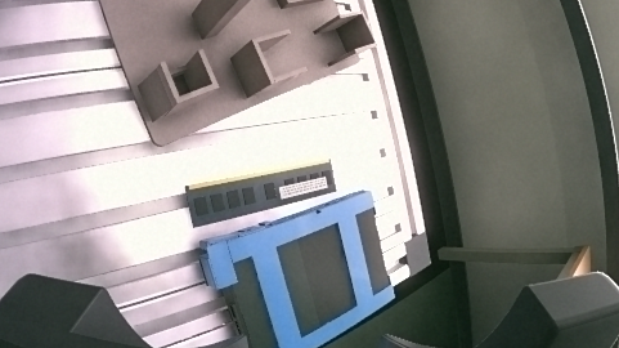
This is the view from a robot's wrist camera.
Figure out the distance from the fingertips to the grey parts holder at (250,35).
About 23.6 cm from the grey parts holder at (250,35).

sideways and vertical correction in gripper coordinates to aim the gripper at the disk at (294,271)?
The in-plane displacement from the gripper axis to the disk at (294,271) amounts to 1.4 cm left and 4.6 cm down.

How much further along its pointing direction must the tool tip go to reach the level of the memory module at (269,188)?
About 14.7 cm, forward only.

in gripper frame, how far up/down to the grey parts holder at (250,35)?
The up/down move of the end effector in its own frame that lines it up with the grey parts holder at (250,35) is 11.7 cm up.

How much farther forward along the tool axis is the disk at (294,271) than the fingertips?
The disk at (294,271) is 10.7 cm ahead.

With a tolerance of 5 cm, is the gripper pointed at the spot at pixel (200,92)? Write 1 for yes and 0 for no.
0

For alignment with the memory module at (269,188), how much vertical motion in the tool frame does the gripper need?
Jog 0.3 cm up.

